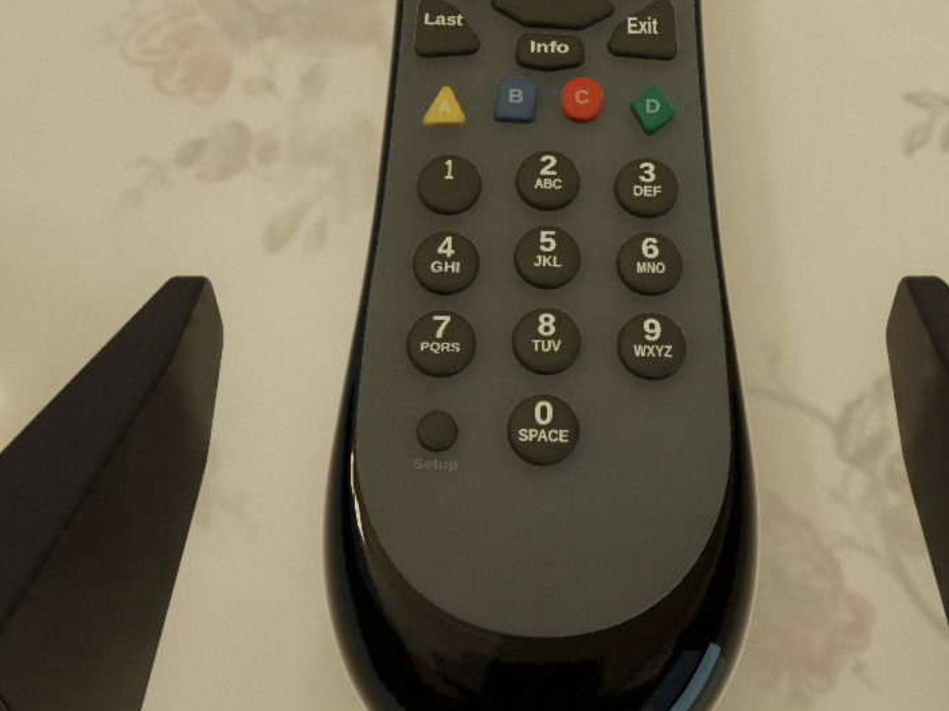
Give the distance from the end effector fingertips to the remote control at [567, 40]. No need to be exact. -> 4 centimetres
